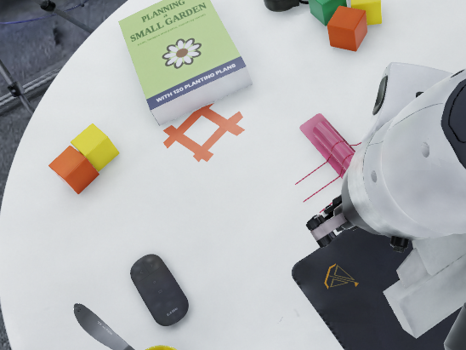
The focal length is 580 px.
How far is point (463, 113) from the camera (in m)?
0.27
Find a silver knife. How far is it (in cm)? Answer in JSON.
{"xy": [105, 333], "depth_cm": 66.1}
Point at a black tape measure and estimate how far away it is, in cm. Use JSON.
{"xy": [282, 0], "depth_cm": 105.0}
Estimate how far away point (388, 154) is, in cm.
33.4
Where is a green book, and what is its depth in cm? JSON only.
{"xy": [174, 44], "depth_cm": 103.4}
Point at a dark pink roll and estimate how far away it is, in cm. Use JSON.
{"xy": [324, 140], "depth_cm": 86.8}
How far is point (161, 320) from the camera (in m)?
0.79
